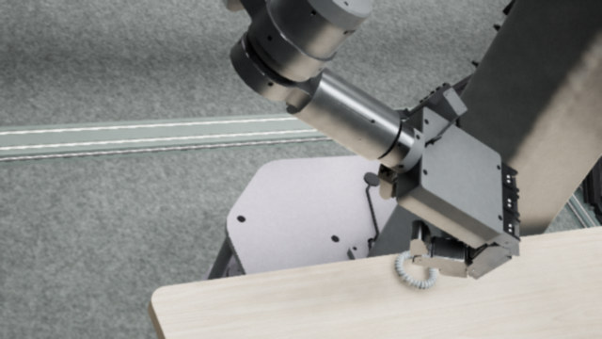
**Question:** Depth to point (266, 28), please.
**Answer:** 0.83 m.

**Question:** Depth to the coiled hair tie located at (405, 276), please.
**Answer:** 1.19 m.

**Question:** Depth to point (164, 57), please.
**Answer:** 2.36 m.

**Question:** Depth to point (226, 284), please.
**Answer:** 1.11 m.

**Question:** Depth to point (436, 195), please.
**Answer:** 0.92 m.

